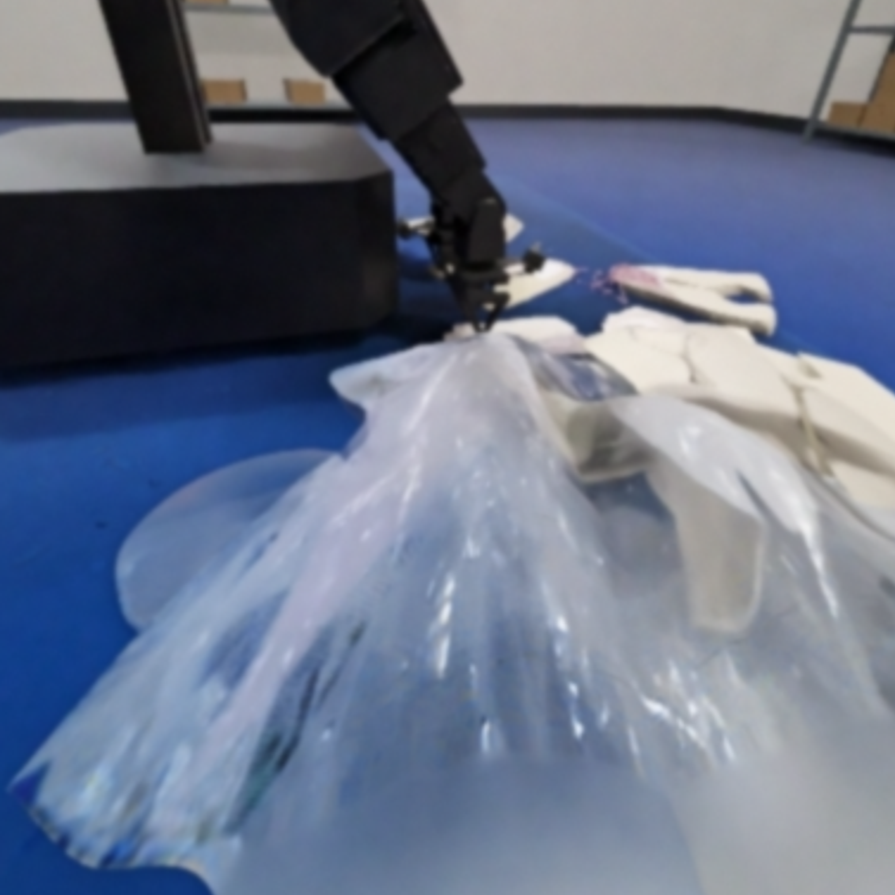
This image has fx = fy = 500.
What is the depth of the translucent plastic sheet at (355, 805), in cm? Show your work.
Physical size ≈ 29.3 cm
Edges: (98, 868), (654, 732)
Size in the image = sqrt((654 - 98)^2 + (868 - 732)^2) = 572 px
Distance = focal length * physical size / size in the image = 500 * 29.3 / 572 = 25.6 cm
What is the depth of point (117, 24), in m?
0.664
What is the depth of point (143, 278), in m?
0.626
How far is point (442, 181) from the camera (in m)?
0.605
